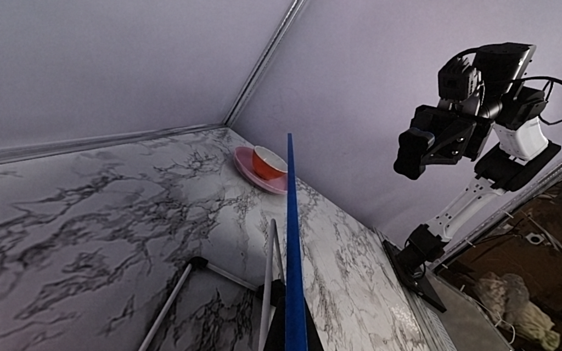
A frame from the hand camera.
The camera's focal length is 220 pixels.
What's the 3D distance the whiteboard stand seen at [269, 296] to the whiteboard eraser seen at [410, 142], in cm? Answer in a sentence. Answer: I'd say 26.6 centimeters.
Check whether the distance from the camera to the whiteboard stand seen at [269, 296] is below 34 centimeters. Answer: yes
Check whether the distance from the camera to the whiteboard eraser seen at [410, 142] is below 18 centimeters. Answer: no
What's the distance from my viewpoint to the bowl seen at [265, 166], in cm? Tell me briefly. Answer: Somewhere near 56.7 centimeters.
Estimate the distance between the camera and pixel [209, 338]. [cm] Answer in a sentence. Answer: I'd say 22.6 centimeters.
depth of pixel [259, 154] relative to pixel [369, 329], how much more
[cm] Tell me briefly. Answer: By about 27.1 centimeters.
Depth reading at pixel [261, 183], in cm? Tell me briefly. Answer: Close to 54.0 centimeters.
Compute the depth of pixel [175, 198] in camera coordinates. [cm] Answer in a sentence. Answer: The depth is 35.9 centimeters.
